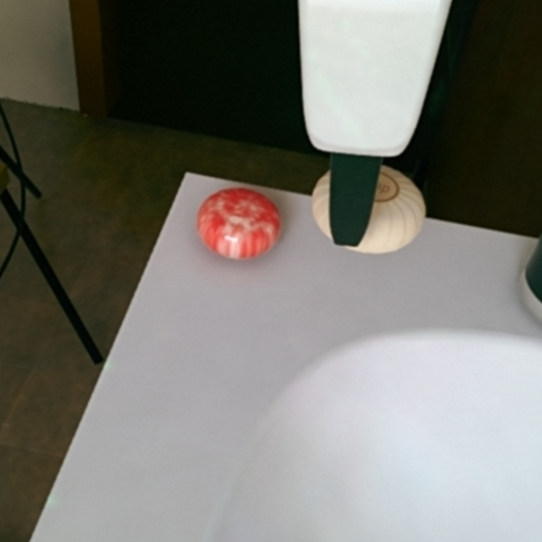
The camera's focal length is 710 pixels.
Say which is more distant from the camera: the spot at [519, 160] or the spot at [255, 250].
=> the spot at [519, 160]
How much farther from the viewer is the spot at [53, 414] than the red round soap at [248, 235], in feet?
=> approximately 3.0 ft
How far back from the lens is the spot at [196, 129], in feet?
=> approximately 6.7 ft
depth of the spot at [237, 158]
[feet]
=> approximately 6.5 ft
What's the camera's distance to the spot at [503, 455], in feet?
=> approximately 1.4 ft
